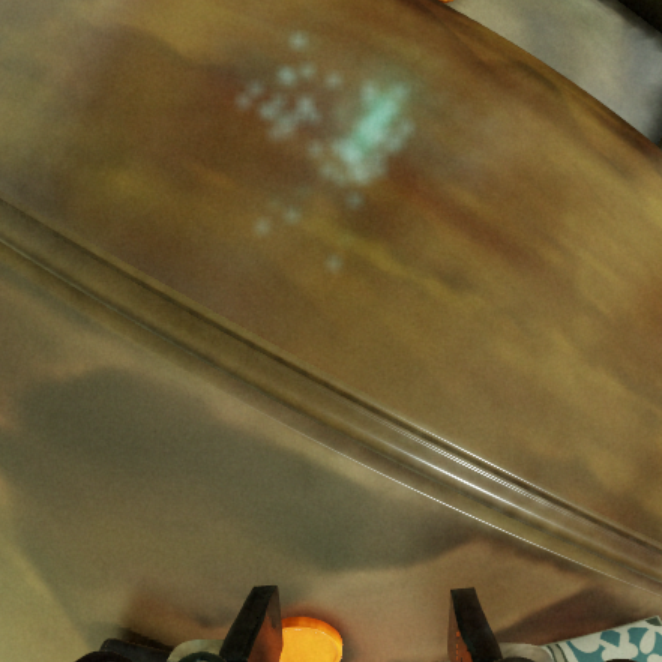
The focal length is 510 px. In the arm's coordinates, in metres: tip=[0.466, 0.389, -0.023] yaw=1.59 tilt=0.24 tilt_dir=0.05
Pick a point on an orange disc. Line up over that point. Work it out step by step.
Orange disc: at (321, 643)
Spot straight below the gripper: (367, 523)
Error right in the image ≈ -0.019 m
Error up in the image ≈ -0.058 m
Image right, in the arm's axes = (cos(yaw), sin(yaw)) = (cos(1.59), sin(1.59)) = (-0.019, 1.000)
Image up, in the arm's axes = (-sin(yaw), cos(yaw)) = (-1.000, -0.019)
Move = error right * image right + error up * image up = -0.019 * (-0.019, 1.000) + (-0.058) * (-1.000, -0.019) = (0.058, -0.018) m
Target = tip + move = (0.466, 0.389) + (0.058, -0.018) = (0.524, 0.371) m
Length of the move = sqrt(0.058^2 + (-0.018)^2) = 0.061 m
Lined up before moving (within 0.02 m)? 0.061 >= 0.02, so no
